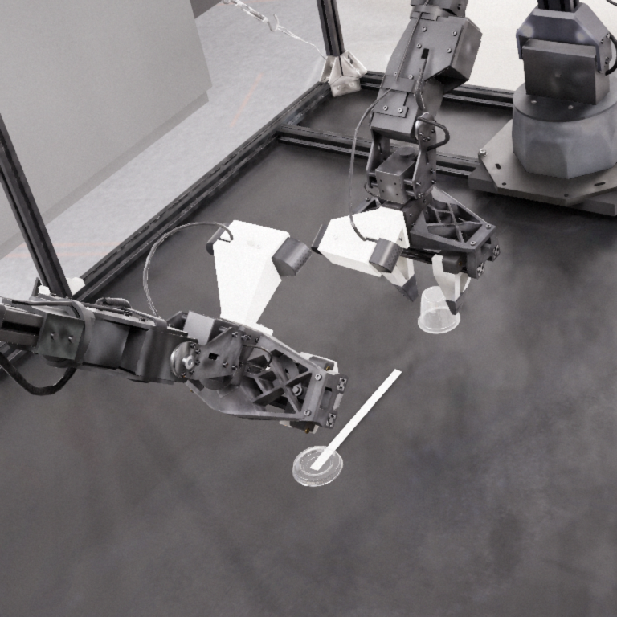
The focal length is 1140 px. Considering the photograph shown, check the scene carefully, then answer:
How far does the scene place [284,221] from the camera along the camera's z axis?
1400 mm

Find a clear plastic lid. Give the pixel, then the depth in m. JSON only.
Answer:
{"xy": [309, 463], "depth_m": 1.053}

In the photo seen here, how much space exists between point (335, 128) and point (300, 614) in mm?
805

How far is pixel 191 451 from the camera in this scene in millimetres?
1105

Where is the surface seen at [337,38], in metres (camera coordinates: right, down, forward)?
(0.042, -0.383, 1.621)

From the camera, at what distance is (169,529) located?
102.8 centimetres

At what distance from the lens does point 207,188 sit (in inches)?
57.67

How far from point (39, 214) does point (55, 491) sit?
321 millimetres

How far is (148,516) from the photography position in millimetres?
1046

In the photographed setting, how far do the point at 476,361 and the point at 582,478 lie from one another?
0.611ft

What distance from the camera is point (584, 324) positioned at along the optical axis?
114.1cm

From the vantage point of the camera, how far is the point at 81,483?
109.9 cm

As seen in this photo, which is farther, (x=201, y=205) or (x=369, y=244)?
(x=201, y=205)

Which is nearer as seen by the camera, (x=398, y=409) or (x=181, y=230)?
(x=398, y=409)

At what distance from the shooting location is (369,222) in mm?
1039

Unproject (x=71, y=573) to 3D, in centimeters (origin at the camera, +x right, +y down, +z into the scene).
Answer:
(-20.9, 23.4, 100.9)

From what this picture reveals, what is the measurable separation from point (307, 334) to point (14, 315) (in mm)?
551

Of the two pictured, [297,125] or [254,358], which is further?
[297,125]
